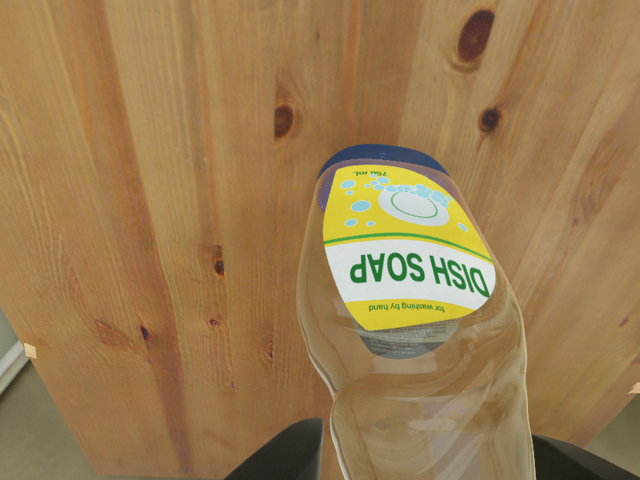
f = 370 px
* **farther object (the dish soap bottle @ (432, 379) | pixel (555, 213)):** pixel (555, 213)
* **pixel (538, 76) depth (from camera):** 24.2 cm
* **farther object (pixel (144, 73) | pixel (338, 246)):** pixel (144, 73)
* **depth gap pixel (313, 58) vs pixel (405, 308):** 10.9 cm
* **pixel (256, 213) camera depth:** 32.1 cm
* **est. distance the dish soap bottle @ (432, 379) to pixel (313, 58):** 21.4 cm
